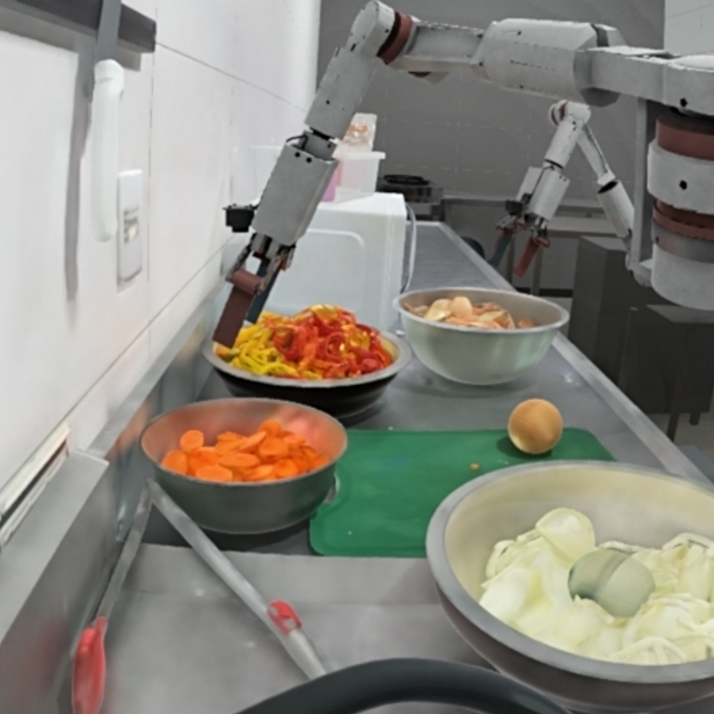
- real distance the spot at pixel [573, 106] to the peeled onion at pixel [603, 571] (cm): 88.8
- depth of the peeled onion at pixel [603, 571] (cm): 50.6
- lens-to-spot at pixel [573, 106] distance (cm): 112.5
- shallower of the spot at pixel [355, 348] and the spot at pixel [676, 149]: spot at pixel [676, 149]
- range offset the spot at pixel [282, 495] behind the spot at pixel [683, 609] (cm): 19.7
